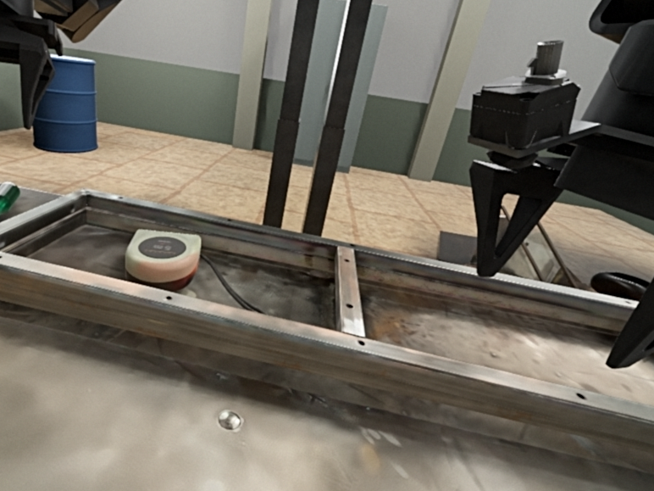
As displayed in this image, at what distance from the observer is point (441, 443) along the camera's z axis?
0.773 ft

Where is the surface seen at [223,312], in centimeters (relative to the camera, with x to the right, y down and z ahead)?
(-7.4, 4.3, 22.5)

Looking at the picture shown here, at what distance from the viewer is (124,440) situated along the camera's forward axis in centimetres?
17.4

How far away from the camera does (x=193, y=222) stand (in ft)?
1.13

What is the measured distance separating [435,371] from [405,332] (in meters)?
0.09

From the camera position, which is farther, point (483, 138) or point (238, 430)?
point (238, 430)

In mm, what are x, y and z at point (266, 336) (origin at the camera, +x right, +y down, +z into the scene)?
(-44, 56, 225)

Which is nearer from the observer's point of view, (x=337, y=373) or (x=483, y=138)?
(x=483, y=138)

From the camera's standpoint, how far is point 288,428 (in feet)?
0.69

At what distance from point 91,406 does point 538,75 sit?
0.26 meters

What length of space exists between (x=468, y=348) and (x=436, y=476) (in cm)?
13.1

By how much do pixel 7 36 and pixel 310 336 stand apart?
376mm

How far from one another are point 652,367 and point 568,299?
0.08 metres

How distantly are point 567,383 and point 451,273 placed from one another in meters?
0.11

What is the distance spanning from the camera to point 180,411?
0.20 meters

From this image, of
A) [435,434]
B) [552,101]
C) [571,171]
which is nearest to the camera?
[552,101]

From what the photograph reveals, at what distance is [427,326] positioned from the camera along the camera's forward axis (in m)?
0.34

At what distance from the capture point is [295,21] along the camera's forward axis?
1.989 feet

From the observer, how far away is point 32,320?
0.712 feet

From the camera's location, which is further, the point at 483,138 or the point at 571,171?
the point at 571,171

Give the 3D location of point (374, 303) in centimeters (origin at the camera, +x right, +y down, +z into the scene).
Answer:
(3.5, 5.2, 35.3)

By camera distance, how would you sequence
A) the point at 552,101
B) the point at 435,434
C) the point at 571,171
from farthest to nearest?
the point at 435,434 > the point at 571,171 > the point at 552,101

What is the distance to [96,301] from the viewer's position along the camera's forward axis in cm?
21.5
